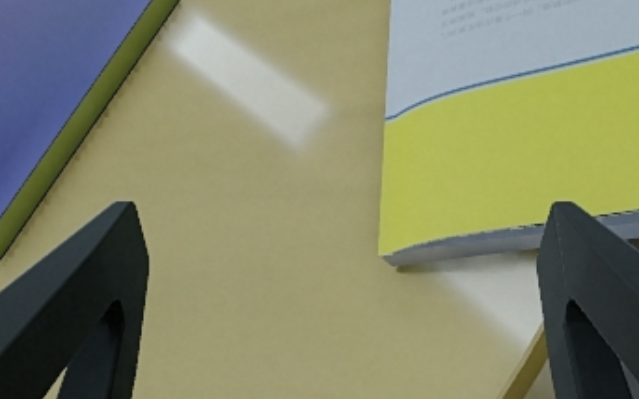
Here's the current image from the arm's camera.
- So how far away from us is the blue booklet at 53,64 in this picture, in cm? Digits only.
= 34.6
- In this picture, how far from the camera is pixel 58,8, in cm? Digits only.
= 36.9
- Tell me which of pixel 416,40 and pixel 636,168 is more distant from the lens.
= pixel 416,40
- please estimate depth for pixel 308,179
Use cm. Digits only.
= 24.4
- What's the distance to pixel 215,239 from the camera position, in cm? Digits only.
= 25.5
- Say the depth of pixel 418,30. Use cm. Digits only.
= 22.9
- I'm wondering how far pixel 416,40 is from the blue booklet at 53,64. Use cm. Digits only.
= 20.0
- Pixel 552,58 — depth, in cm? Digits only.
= 19.6
